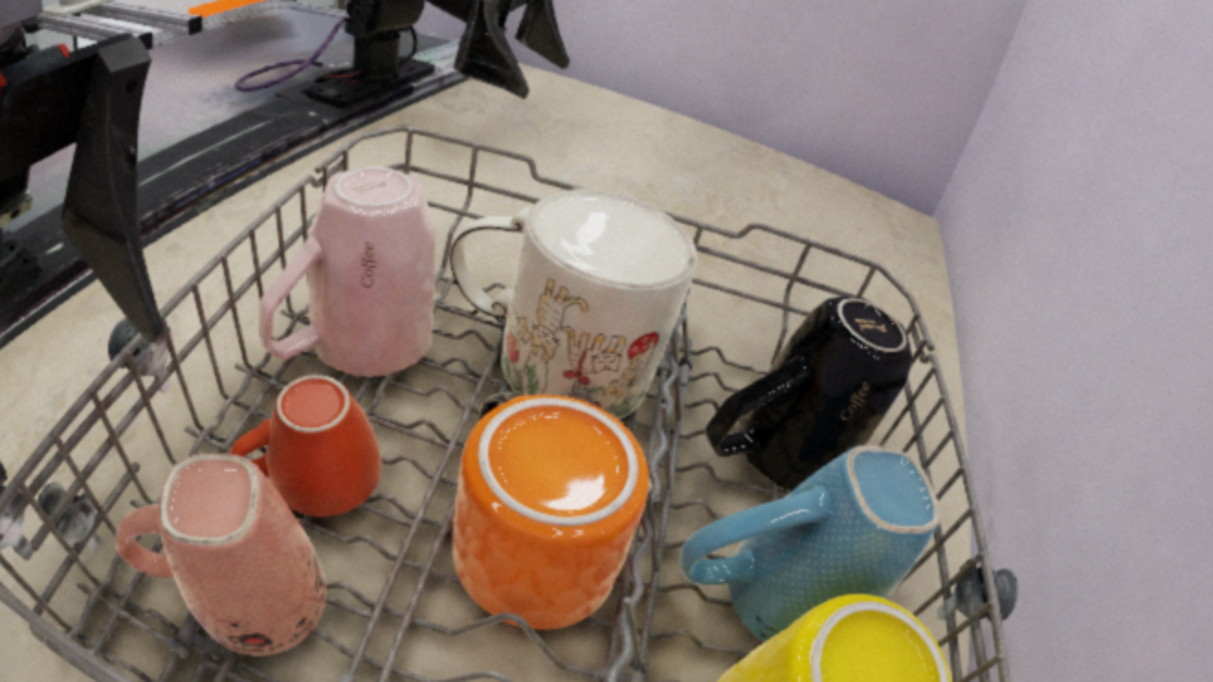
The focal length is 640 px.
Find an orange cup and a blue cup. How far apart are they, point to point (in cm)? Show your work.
Orange cup: pixel (575, 464), depth ≈ 27.7 cm
Blue cup: pixel (874, 514), depth ≈ 25.7 cm
Gap in the image plane ≈ 13.3 cm
Depth gap = 27.7 - 25.7 = 2.0 cm
Distance = √(gap in the image plane² + depth gap²) = √(13.3² + 2.0²) = 13.4 cm
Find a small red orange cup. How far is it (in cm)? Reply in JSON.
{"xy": [325, 473], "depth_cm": 29.2}
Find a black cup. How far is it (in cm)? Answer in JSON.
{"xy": [795, 429], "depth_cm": 37.0}
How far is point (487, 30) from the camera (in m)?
0.60
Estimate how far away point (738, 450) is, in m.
0.39
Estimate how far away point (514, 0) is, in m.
0.65
